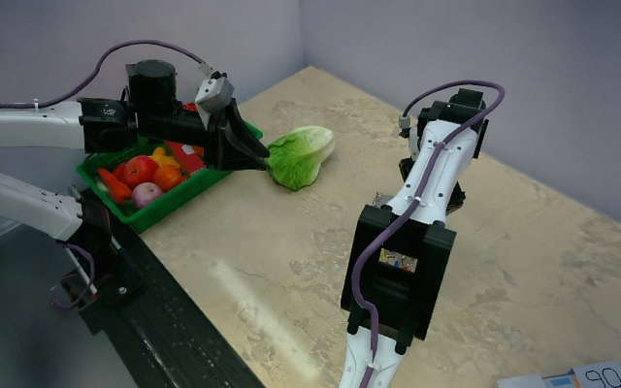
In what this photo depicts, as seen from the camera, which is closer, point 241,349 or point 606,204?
point 241,349

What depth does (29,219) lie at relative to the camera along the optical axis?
2.287 ft

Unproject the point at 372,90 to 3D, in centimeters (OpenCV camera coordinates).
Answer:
(17.0, -28.6, 120.8)

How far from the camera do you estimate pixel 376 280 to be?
1.450ft

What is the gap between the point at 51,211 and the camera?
0.704 m

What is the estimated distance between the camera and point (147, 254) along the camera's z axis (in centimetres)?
91.4

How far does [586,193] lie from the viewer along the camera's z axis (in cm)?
89.0

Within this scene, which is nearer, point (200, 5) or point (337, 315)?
point (337, 315)

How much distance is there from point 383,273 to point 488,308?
41.0 cm

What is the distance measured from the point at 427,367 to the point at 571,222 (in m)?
0.433

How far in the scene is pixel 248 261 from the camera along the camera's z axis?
0.867m

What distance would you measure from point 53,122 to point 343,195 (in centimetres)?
57.0

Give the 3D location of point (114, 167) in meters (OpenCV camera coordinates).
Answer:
(-0.476, -0.065, 1.058)

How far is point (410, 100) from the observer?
1.117 meters

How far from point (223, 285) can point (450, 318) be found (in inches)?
16.42

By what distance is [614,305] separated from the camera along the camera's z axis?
748 mm

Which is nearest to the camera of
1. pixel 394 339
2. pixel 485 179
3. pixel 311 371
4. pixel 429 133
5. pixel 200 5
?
pixel 394 339
